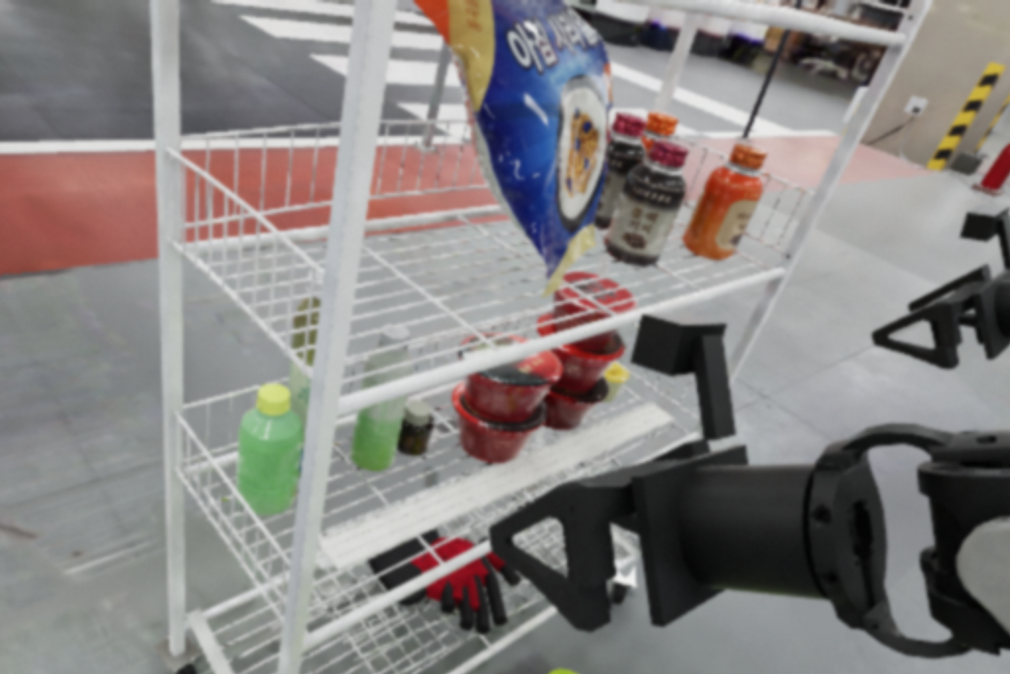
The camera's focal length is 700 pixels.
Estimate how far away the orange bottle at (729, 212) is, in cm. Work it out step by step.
Actual span: about 6.6 cm
Edges: (697, 199), (749, 221)
Span in the image = sqrt((749 - 697)^2 + (221 - 199)^2) = 56 px
Depth = focal length * actual span / span in the image = 700 * 6.6 / 56 = 82.5 cm
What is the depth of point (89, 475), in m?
1.225
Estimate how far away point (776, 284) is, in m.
0.889
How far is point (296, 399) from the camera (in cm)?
72.3
